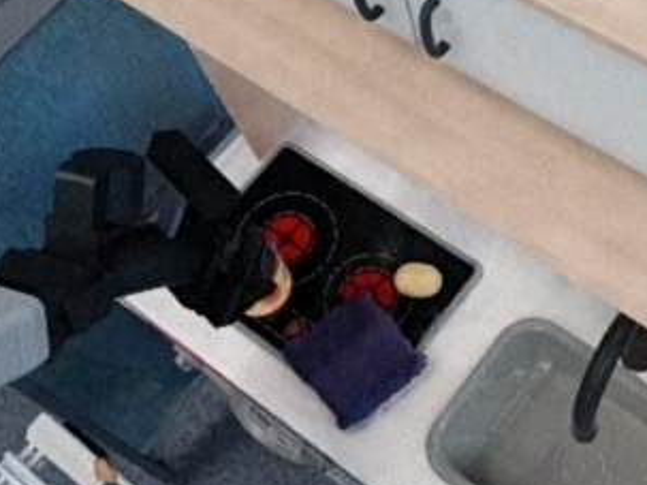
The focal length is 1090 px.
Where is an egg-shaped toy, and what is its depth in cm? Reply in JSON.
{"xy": [423, 283], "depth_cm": 104.0}
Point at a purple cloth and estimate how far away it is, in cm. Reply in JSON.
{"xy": [372, 347], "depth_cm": 103.9}
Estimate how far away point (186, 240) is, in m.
0.920
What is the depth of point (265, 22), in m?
0.718
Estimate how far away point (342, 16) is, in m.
0.713
